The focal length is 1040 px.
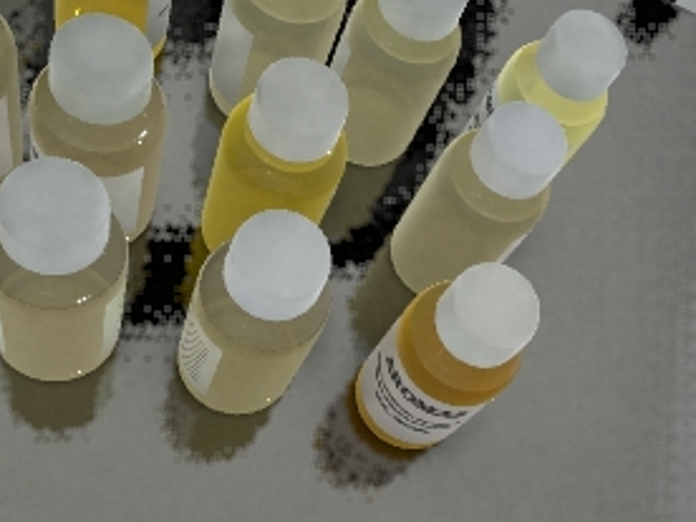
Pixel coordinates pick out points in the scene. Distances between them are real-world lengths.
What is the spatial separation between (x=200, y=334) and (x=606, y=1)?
0.960 ft

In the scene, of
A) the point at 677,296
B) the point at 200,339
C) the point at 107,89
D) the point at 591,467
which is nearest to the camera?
the point at 107,89

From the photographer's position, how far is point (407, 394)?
0.346m

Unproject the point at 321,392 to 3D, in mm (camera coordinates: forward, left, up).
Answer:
(393, 9, -50)

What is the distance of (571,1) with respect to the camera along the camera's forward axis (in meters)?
0.506

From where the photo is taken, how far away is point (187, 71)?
0.437 m

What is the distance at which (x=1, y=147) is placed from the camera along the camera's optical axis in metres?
0.369

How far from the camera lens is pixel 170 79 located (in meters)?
0.434

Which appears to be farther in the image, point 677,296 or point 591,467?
point 677,296

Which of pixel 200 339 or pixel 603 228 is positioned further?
pixel 603 228

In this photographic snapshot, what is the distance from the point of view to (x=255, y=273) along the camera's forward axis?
29.9 cm

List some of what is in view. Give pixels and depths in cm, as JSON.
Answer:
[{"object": "pale bottle", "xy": [29, 334], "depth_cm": 33.0}]

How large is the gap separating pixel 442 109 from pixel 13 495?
0.771 feet

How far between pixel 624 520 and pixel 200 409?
0.559ft

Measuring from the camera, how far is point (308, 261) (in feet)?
0.998

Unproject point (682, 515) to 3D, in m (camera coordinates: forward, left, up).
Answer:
(0.407, -0.135, -0.103)

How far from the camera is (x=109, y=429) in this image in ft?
1.214

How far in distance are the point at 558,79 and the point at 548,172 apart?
1.87 inches
